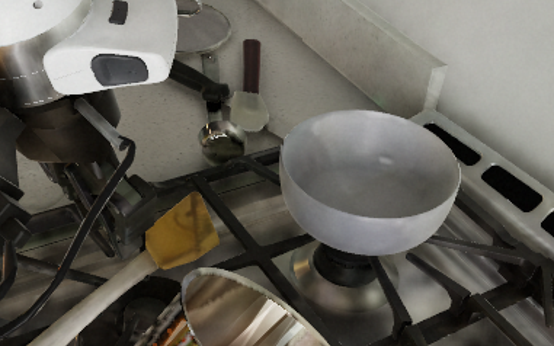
[INFO] far object the point at x=34, y=76 vs the yellow spatula at x=176, y=226: The yellow spatula at x=176, y=226
[INFO] the point at x=93, y=189 distance to camera: 0.528 m
[INFO] depth excess of the steel scoop at x=220, y=147 over the point at x=101, y=50: 0.445 m
